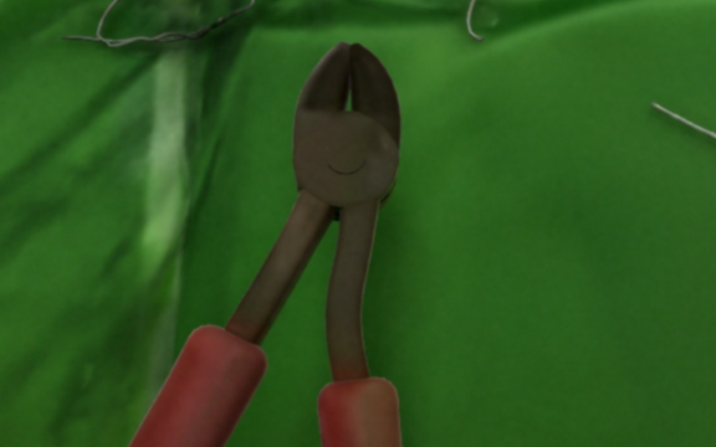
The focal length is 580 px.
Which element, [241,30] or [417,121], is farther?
[241,30]

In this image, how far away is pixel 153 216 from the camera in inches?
7.99

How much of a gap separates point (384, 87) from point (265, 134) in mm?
72

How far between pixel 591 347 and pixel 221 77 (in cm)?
15.1

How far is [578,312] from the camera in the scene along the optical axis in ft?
0.501

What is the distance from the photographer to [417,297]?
15.6 cm

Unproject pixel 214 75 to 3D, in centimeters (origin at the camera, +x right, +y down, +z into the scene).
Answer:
(-5.2, -5.4, 21.2)

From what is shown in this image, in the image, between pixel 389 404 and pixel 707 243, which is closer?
pixel 389 404

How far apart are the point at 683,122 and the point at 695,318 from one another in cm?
5.7

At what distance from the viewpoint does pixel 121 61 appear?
223 millimetres

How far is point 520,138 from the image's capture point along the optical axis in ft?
0.558

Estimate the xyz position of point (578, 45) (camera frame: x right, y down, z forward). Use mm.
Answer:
(69, -56, 180)

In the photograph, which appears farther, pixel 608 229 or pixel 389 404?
pixel 608 229

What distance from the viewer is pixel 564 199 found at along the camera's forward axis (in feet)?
0.536

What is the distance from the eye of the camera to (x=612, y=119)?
0.171m

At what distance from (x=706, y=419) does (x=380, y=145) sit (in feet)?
0.356

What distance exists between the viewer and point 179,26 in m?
0.229
